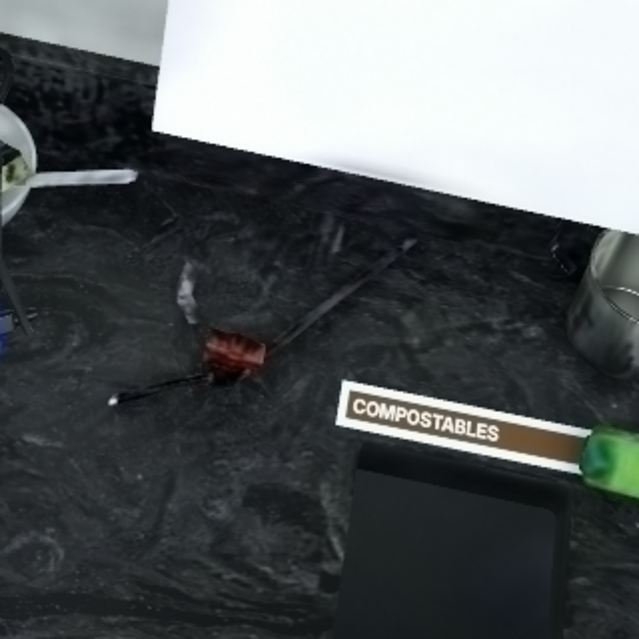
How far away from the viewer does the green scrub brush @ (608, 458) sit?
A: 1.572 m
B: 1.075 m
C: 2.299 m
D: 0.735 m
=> B
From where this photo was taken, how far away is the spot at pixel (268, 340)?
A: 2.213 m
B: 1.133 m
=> B
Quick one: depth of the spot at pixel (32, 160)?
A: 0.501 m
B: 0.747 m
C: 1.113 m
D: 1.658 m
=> C
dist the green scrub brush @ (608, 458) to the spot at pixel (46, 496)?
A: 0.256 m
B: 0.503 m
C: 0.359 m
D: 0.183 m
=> C
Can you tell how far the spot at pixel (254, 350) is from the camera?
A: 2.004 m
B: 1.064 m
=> B
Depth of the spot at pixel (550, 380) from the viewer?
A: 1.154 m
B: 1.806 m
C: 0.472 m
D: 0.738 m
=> A
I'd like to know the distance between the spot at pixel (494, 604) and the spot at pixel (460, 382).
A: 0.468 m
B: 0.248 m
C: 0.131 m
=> A
